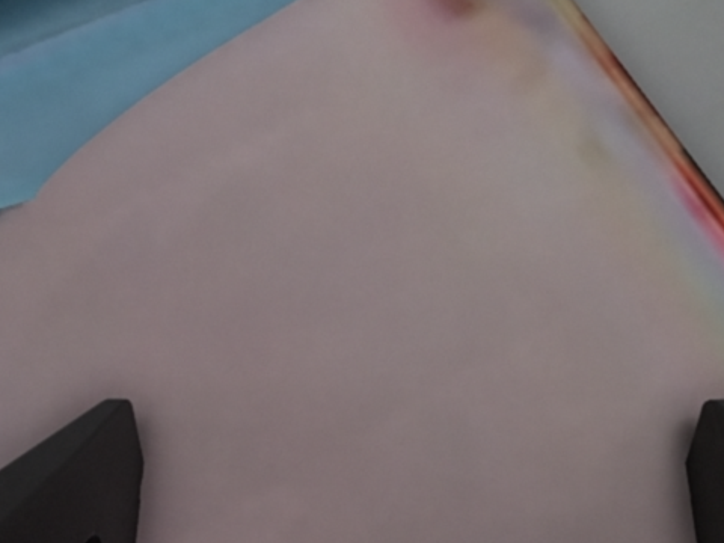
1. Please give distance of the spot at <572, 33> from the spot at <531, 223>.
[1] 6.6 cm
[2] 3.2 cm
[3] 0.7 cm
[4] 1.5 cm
[2]
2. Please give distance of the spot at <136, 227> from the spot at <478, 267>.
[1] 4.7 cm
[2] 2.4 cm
[1]
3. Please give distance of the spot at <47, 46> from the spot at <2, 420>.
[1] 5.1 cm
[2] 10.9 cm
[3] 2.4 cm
[1]
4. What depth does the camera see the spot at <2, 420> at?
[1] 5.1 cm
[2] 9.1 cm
[2]
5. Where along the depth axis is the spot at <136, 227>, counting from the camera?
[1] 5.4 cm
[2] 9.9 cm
[2]
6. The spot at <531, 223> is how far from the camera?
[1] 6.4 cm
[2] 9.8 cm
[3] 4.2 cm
[2]
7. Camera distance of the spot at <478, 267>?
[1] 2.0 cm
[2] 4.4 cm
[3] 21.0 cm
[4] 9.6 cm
[4]
